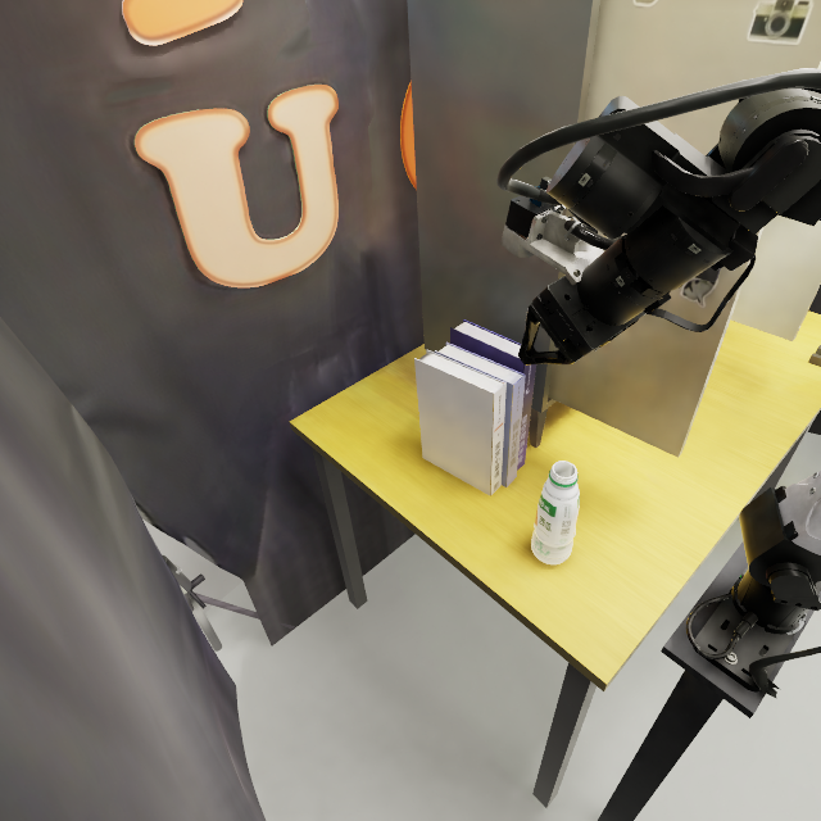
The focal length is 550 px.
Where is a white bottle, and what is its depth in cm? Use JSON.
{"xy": [558, 525], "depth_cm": 83.4}
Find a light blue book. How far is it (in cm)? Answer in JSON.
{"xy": [511, 391], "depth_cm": 88.8}
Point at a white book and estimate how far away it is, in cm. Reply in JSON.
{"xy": [456, 443], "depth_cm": 100.4}
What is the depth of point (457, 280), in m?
1.017
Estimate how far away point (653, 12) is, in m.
0.608
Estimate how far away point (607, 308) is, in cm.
43.6
